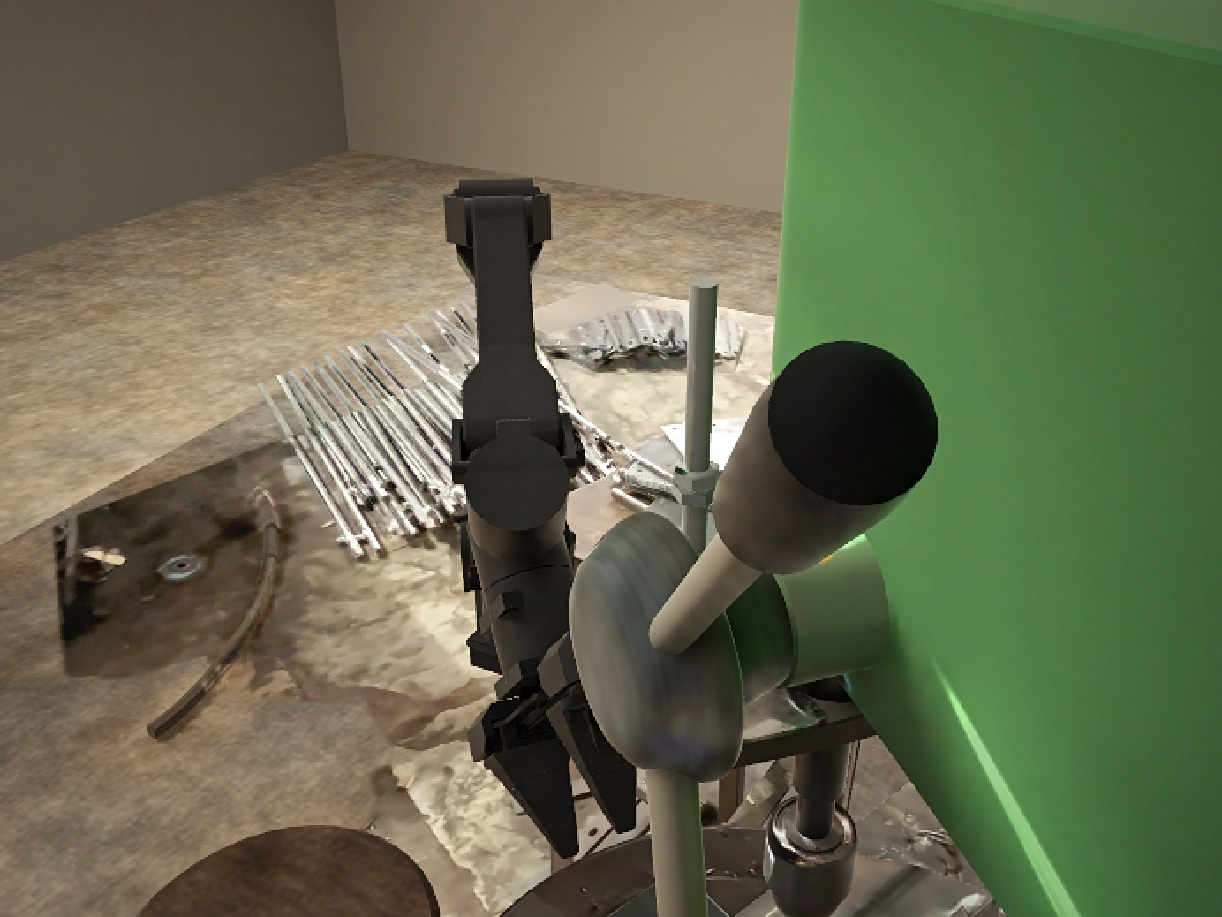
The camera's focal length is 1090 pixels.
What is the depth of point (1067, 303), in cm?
23.8
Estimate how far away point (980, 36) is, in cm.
25.5
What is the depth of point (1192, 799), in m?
0.222
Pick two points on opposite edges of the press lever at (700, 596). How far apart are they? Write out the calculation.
True span ~ 6.7 cm
Edge pixels: (595, 545), (792, 642)
Apparent span = sqrt((792 - 595)**2 + (642 - 545)**2) = 220 px
